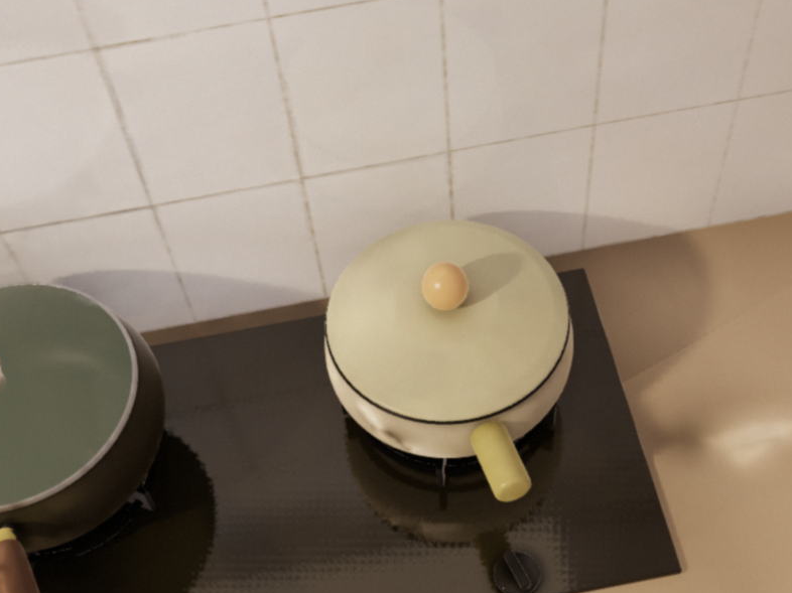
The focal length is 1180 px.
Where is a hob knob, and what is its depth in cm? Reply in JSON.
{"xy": [507, 570], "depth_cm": 115.8}
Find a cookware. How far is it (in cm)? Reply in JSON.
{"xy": [435, 314], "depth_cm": 112.4}
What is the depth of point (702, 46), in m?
1.141
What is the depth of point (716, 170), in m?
1.298
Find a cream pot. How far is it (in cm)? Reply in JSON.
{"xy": [504, 458], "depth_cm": 107.7}
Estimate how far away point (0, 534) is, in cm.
102.5
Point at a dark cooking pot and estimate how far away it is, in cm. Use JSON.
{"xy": [141, 432], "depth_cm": 109.7}
